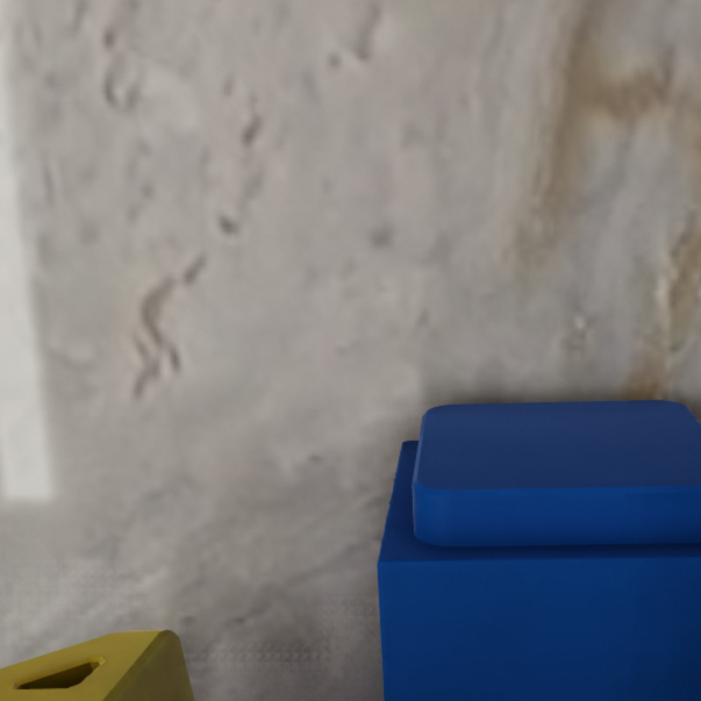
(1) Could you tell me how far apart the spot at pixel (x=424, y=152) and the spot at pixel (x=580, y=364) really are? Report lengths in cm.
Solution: 3 cm.
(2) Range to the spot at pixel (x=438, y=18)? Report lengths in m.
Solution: 0.10 m.
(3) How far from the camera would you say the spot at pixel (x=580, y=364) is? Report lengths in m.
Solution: 0.10 m.
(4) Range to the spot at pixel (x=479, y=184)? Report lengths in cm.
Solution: 10 cm.
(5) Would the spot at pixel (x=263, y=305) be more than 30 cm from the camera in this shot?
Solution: No.
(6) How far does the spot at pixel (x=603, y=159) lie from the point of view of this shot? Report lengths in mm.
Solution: 99 mm.
